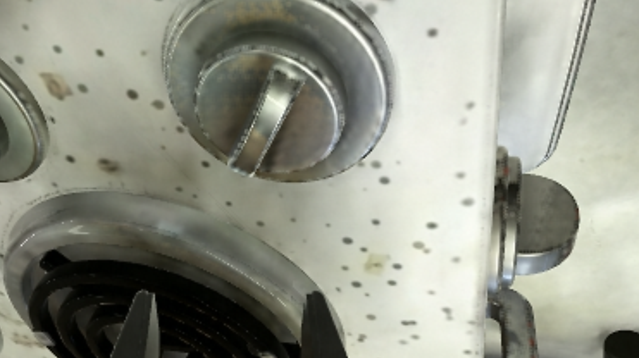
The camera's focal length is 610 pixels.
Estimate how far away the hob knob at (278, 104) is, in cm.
13.2
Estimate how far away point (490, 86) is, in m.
0.126
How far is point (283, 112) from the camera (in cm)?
12.1
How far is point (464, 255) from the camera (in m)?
0.166
